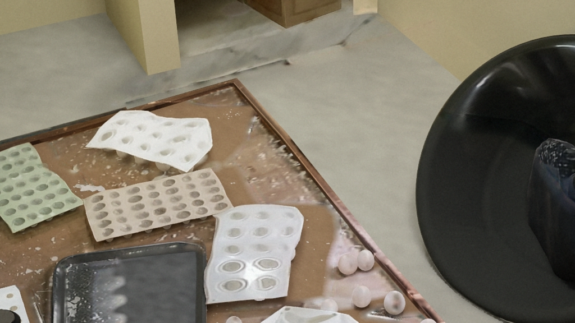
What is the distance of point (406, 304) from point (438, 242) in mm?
809

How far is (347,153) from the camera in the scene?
333.8 cm

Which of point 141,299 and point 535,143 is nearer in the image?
point 141,299

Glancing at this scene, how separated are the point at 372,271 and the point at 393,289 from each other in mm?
70

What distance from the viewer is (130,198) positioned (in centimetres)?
234.3

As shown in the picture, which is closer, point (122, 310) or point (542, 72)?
point (122, 310)

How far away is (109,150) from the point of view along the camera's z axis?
252.6 centimetres

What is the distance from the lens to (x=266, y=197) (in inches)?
93.62

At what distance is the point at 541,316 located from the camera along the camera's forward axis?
2605mm

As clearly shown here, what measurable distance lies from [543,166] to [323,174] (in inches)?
29.06

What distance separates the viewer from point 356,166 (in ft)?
10.743

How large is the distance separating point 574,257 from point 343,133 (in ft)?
3.308

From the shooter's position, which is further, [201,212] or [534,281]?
[534,281]

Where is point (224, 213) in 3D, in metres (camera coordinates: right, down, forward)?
(-0.141, 0.116, 2.287)

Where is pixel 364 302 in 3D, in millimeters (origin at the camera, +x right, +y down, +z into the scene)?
(153, 282, 2045)

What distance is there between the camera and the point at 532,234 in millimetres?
2900

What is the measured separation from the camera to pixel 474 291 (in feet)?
8.986
